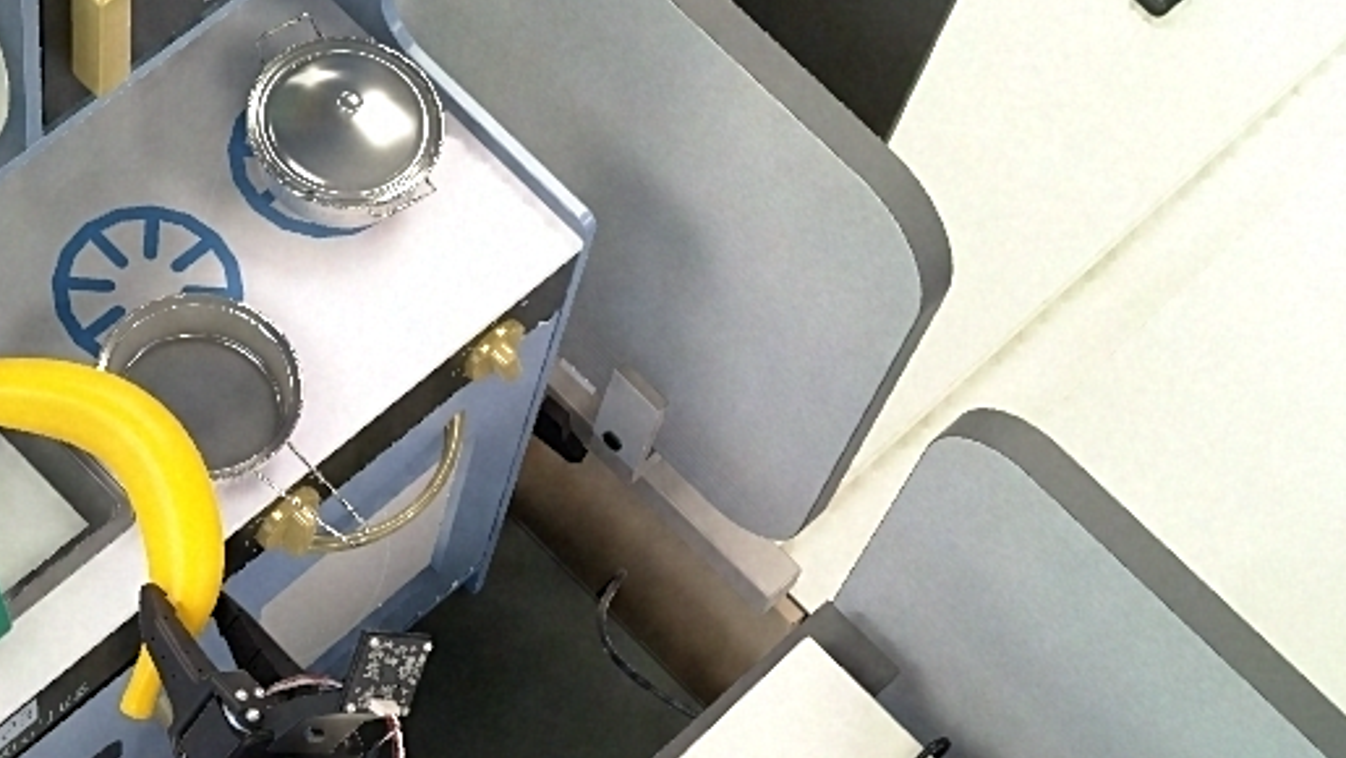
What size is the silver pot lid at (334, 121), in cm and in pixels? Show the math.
True size ≈ 9.2 cm
Edges: (254, 121), (436, 121)
Size in pixels = 436 - 254 = 182 px
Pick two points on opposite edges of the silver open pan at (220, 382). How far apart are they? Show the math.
True size ≈ 16.0 cm
Edges: (144, 304), (368, 529)
Size in pixels = sqrt((368 - 144)^2 + (529 - 304)^2) = 317 px
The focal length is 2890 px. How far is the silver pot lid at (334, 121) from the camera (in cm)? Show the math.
Depth = focal length * true size / size in pixels = 2890 * 9.2 / 182 = 146.1 cm
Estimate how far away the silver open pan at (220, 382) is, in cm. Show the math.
Depth = focal length * true size / size in pixels = 2890 * 16.0 / 317 = 145.9 cm
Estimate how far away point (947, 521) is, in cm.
151.4
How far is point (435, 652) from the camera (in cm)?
189.5
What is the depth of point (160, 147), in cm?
146.8
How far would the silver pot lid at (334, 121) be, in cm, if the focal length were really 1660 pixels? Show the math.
Depth = focal length * true size / size in pixels = 1660 * 9.2 / 182 = 83.9 cm
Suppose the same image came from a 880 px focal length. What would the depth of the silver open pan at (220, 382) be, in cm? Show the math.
Depth = focal length * true size / size in pixels = 880 * 16.0 / 317 = 44.4 cm
